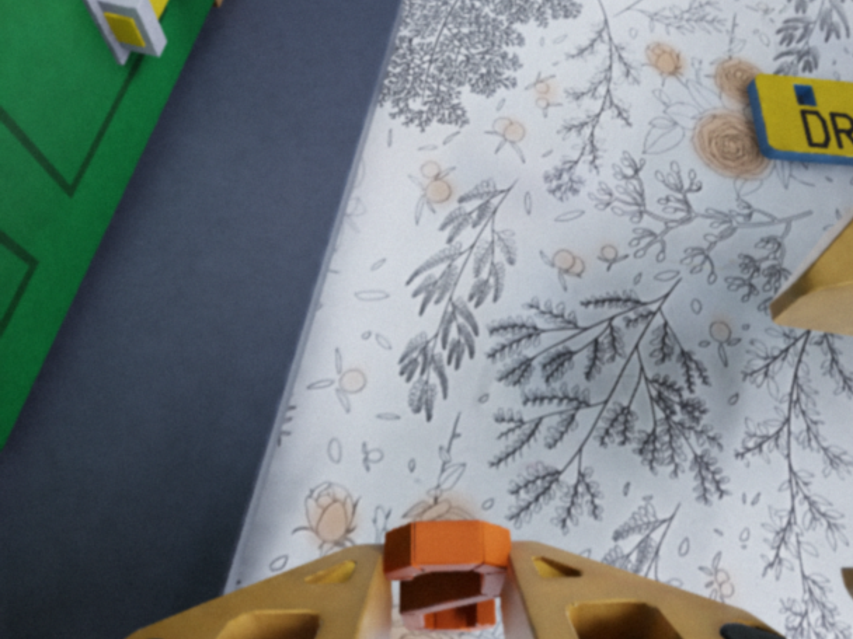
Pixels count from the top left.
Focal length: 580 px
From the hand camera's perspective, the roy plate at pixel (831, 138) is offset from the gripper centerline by 4.8 cm up.
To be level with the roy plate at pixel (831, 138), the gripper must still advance 20.9 cm.
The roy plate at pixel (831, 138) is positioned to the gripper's right.
